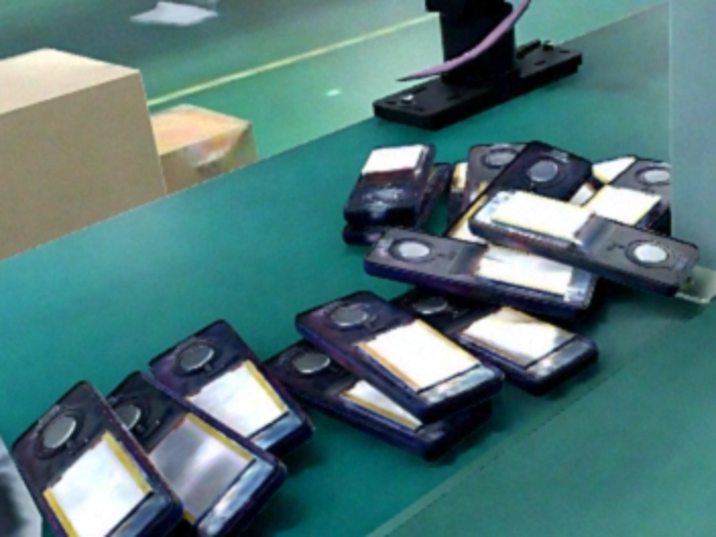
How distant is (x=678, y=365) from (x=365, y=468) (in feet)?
0.522

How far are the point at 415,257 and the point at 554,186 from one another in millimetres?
110

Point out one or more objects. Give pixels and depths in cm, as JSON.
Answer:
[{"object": "heaped phone", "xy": [513, 281], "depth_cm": 55.1}, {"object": "grey strut", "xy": [712, 153], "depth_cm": 55.1}]

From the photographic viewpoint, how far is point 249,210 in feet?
2.479

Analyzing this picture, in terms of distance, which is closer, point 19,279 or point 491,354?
point 491,354

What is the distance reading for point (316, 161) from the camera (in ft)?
2.716

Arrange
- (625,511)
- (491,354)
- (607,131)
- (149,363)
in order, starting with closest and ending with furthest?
(625,511)
(491,354)
(149,363)
(607,131)

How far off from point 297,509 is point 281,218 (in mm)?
314

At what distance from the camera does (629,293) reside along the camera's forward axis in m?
0.578

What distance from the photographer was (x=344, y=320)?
0.543m

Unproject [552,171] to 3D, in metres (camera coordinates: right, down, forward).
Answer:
(0.115, -0.057, 0.638)

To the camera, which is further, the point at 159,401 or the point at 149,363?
the point at 149,363

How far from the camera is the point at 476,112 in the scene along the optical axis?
882mm

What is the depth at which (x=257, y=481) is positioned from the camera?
0.436m

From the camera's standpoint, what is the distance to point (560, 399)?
49.7cm

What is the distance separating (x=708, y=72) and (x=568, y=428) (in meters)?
0.196

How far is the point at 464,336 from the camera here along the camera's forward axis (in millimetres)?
533

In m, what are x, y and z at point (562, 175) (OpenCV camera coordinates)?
(0.121, -0.055, 0.635)
